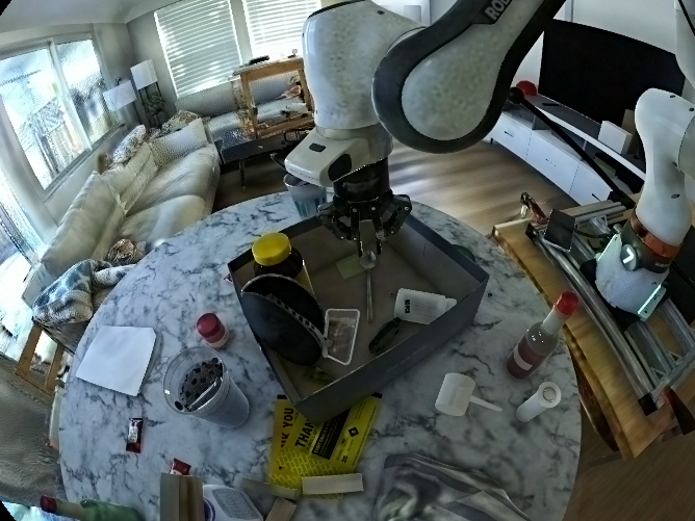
camera-to-brown rectangular block at (171,503) distance (mm): 171
depth at the red capped sauce bottle at (537,353) (mm): 315
depth order the white pill bottle at (428,309) vs the clear plastic cup at (222,395) - farther: white pill bottle
the yellow packets at (304,439) observed depth (mm): 357
less depth (the point at (350,100) vs the point at (257,255)): point at (350,100)
